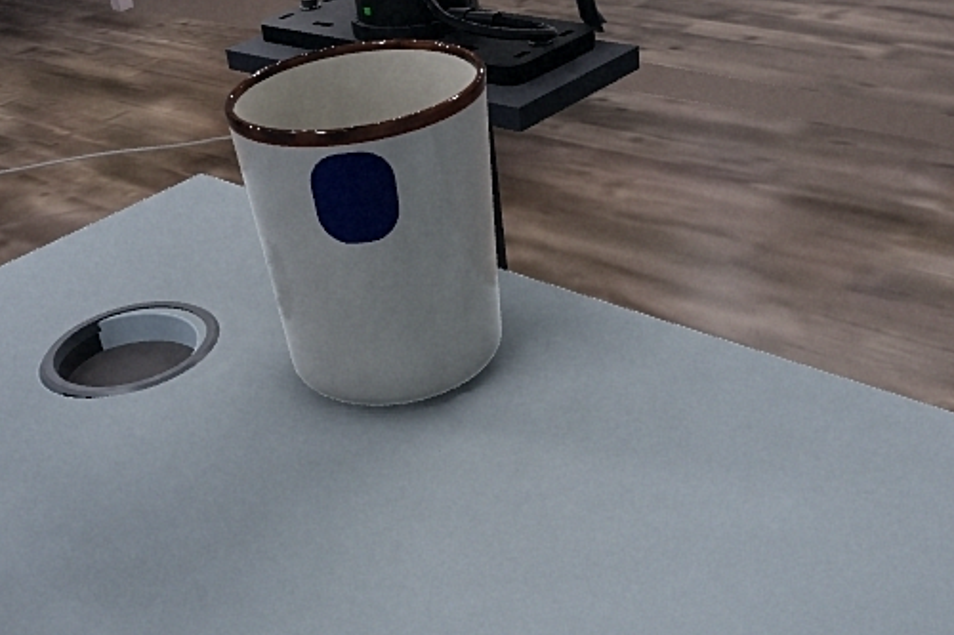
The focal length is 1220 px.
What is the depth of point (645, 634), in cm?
28.4
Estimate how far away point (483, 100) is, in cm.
35.3
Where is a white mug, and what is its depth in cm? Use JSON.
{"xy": [334, 142], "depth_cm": 32.8}
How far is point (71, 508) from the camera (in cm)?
35.6
